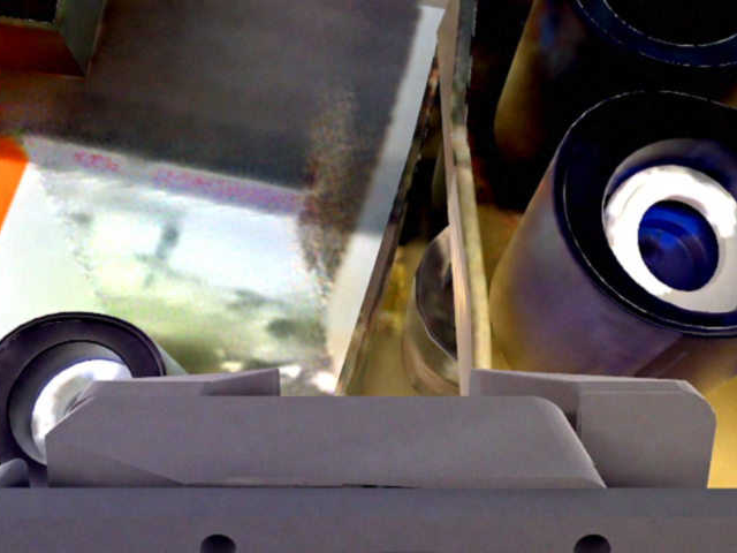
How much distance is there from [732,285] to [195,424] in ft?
0.704

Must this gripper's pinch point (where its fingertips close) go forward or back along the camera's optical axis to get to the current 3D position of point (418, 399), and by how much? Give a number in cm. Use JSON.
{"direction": "back", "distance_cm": 8.1}

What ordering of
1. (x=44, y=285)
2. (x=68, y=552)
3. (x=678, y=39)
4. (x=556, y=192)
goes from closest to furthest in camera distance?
(x=68, y=552) < (x=556, y=192) < (x=678, y=39) < (x=44, y=285)

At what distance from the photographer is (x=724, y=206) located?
26.2 centimetres

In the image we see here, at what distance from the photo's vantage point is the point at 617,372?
0.257m

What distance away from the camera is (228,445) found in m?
0.097

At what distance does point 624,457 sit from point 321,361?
0.374 m

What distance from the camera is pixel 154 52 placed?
554 mm

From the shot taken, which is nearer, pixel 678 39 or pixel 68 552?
pixel 68 552

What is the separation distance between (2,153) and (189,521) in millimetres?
516

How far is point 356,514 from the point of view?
80 millimetres

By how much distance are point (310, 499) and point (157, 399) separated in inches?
1.27

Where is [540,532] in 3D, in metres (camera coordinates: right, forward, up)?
(0.018, 0.080, -0.027)

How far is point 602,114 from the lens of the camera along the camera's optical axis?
0.245 m

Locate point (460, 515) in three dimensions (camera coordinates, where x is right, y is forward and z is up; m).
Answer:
(0.010, 0.080, -0.025)

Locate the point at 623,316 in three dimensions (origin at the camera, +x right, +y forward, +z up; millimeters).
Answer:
(75, 223, -12)

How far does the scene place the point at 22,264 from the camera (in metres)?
0.495

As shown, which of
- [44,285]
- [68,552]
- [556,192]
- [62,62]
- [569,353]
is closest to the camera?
[68,552]

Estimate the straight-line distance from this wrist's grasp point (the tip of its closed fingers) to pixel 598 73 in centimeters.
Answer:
15.2

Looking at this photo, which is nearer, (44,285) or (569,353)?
(569,353)

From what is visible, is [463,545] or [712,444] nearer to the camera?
[463,545]

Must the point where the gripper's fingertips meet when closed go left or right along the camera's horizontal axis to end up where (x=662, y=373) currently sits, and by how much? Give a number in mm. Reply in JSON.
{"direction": "right", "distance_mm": 94}

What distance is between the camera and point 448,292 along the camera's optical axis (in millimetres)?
407

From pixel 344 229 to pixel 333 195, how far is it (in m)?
0.027

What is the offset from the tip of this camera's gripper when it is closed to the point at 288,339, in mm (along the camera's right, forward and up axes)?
(-53, 295, -11)

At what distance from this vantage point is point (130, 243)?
19.74 inches

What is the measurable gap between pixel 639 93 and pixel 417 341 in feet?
0.605
